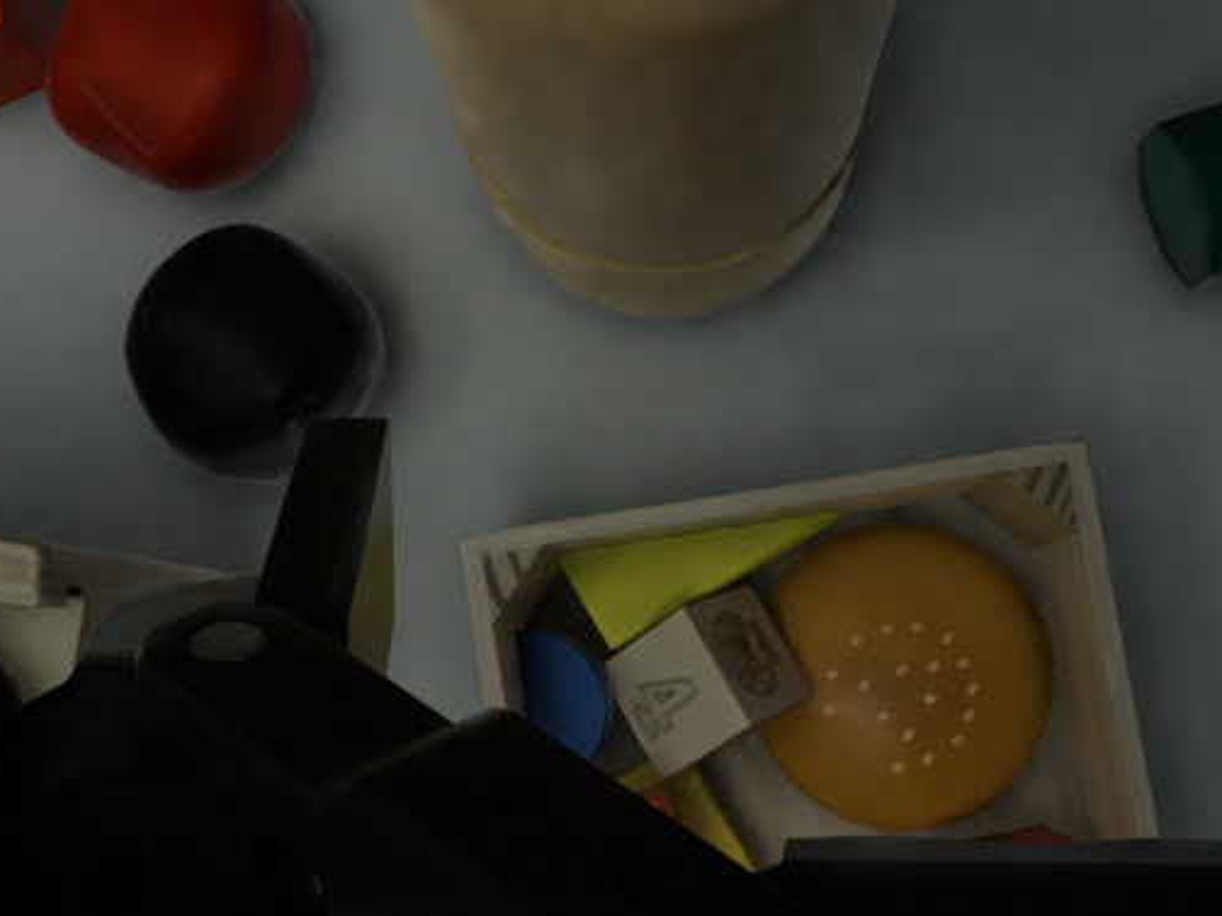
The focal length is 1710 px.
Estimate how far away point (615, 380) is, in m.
0.420
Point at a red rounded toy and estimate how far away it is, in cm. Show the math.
Position in the image: (202, 98)
Endpoints: (46, 77), (310, 77)
Size in pixels = 310 - 46 = 264 px
Actual size ≈ 6.3 cm
Distance = focal length · actual size / size in pixels = 1710 · 6.3 / 264 = 40.8 cm
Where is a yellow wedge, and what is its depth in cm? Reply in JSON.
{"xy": [623, 603], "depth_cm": 38.2}
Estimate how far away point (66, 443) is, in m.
0.423
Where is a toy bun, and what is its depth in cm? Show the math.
Position in the image: (897, 722)
Endpoints: (901, 830), (913, 522)
Size in pixels = √((913 - 901)² + (830 - 522)²) = 308 px
Actual size ≈ 7.1 cm
Distance = focal length · actual size / size in pixels = 1710 · 7.1 / 308 = 39.4 cm
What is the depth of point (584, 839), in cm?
8.8
